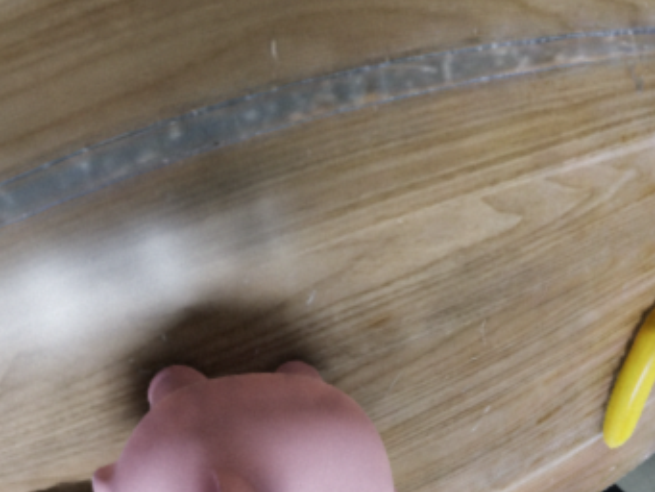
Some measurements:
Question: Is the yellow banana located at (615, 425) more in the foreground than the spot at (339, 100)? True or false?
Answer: false

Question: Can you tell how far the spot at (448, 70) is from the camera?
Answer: about 280 millimeters

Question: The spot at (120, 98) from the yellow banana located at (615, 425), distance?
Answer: about 478 millimeters

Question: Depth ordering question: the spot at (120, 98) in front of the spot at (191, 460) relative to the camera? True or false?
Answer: false

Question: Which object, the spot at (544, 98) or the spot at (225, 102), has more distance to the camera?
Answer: the spot at (544, 98)

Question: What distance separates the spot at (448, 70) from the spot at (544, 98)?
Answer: about 78 millimeters

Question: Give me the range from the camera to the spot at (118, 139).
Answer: about 225 millimeters

